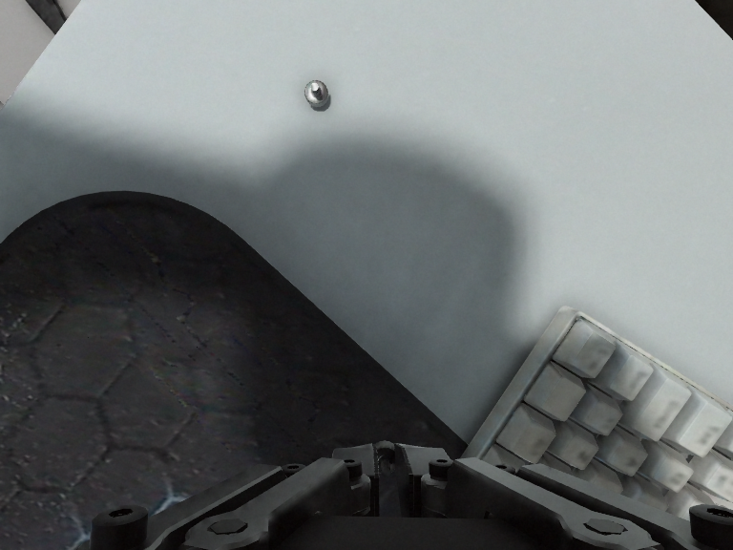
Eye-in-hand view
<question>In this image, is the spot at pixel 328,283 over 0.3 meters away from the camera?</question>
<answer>No.</answer>
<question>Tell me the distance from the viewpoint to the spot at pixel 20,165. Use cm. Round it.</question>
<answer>20 centimeters.</answer>
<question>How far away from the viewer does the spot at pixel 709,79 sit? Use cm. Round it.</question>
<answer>21 centimeters.</answer>
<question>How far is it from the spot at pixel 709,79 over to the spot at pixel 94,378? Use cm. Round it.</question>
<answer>34 centimeters.</answer>
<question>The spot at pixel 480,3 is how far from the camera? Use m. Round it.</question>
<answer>0.20 meters.</answer>
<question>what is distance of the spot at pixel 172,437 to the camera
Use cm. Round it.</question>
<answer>22 centimeters.</answer>
